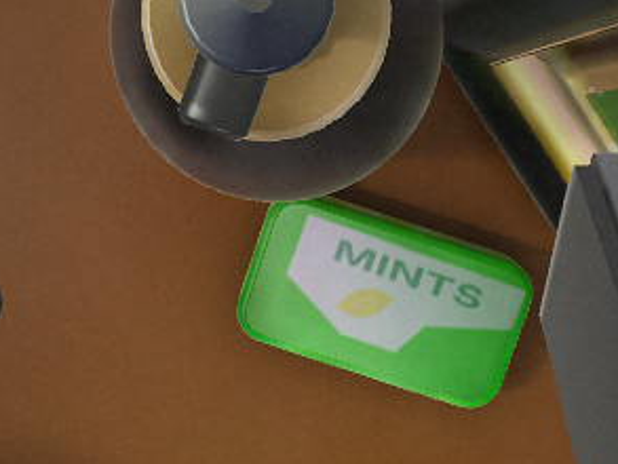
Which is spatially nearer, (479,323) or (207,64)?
(207,64)

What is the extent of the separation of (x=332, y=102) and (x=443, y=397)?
0.603 ft

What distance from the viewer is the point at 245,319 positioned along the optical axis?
1.004 ft

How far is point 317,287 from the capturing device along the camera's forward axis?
30.5 centimetres

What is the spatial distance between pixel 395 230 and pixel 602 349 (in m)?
0.207

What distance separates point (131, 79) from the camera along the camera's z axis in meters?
0.195

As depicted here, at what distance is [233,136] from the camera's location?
0.114 m

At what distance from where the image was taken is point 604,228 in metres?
0.097

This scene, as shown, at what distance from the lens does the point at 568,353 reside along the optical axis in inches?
4.25

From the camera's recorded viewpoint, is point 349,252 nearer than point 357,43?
No

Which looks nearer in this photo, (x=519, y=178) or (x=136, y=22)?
(x=136, y=22)

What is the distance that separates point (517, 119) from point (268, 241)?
85 mm

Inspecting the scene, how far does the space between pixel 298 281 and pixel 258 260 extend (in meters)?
0.014

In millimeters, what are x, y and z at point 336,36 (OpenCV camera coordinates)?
(4, -29, 145)

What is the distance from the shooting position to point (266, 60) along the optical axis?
0.111 m

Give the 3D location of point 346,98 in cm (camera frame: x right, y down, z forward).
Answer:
(0.6, -2.0, 14.6)

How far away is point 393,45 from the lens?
0.185 metres
